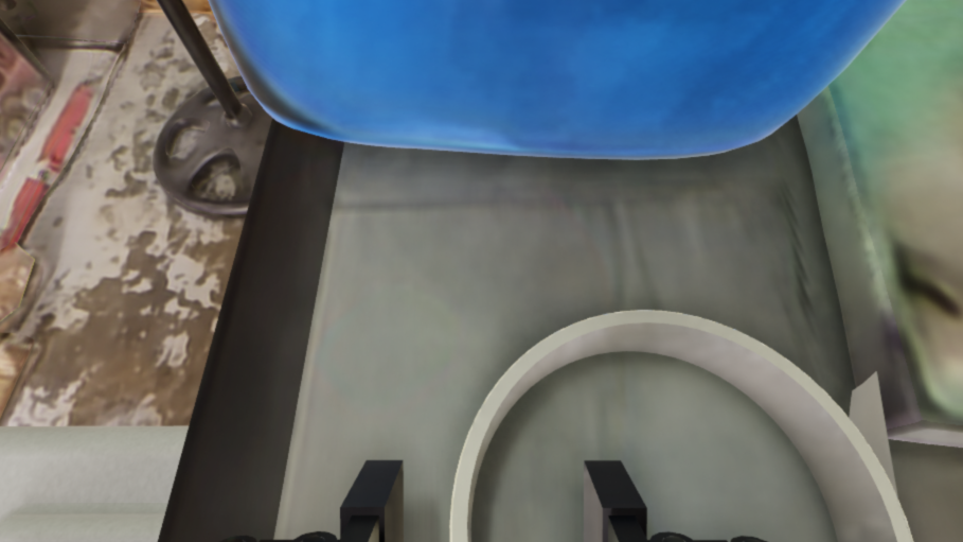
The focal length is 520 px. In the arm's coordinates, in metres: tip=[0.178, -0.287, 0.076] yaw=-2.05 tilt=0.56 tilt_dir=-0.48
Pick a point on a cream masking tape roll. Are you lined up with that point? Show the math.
Cream masking tape roll: pixel (861, 521)
Spot straight below the gripper: (494, 514)
Error right in the image ≈ 0.073 m
Error up in the image ≈ -0.002 m
Image right, in the arm's axes = (cos(yaw), sin(yaw)) = (cos(-2.05), sin(-2.05)) = (-0.461, -0.887)
Image up, in the arm's axes = (-sin(yaw), cos(yaw)) = (0.887, -0.461)
Move = error right × image right + error up × image up = 0.073 × (-0.461, -0.887) + (-0.002) × (0.887, -0.461) = (-0.035, -0.064) m
Target = tip + move = (0.178, -0.287) + (-0.035, -0.064) = (0.143, -0.351) m
Distance to move = √((-0.035)² + (-0.064)²) = 0.073 m
Lined up (within 0.02 m)? 0.073 ≥ 0.02, so no
